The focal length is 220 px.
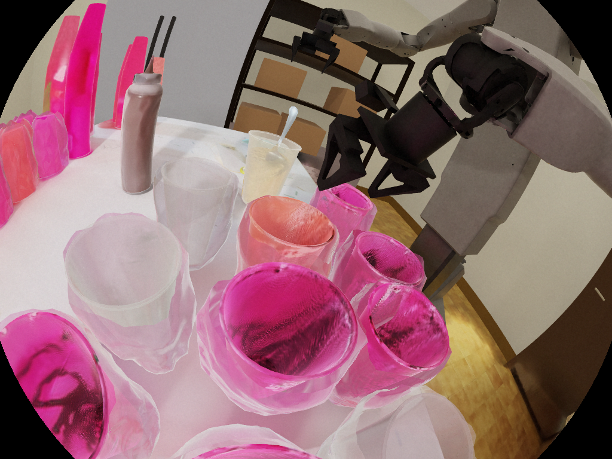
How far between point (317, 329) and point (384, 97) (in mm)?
249

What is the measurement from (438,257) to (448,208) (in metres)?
0.128

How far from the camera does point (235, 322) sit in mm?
137

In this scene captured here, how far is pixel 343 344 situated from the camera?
0.112 metres

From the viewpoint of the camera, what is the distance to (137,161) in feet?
0.899

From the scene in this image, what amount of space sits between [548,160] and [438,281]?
1.633 ft

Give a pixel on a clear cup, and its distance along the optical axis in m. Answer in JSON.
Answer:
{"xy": [147, 264], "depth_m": 0.139}

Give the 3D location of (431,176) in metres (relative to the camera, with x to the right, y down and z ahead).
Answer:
(0.145, -0.061, 0.225)

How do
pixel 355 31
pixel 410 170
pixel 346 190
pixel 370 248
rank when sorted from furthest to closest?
pixel 355 31
pixel 346 190
pixel 370 248
pixel 410 170

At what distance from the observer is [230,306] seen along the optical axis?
0.390 feet

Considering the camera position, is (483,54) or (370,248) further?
(370,248)

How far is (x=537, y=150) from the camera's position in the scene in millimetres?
126

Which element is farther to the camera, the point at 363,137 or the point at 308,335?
the point at 363,137

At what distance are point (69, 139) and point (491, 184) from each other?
94.4 centimetres

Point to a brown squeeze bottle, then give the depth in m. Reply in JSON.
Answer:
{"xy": [142, 104], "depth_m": 0.226}

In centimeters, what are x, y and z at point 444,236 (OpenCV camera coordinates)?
(34.3, 1.7, 48.1)

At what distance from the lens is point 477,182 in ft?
1.325

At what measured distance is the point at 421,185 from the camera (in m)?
0.246

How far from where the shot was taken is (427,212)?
53.2 centimetres
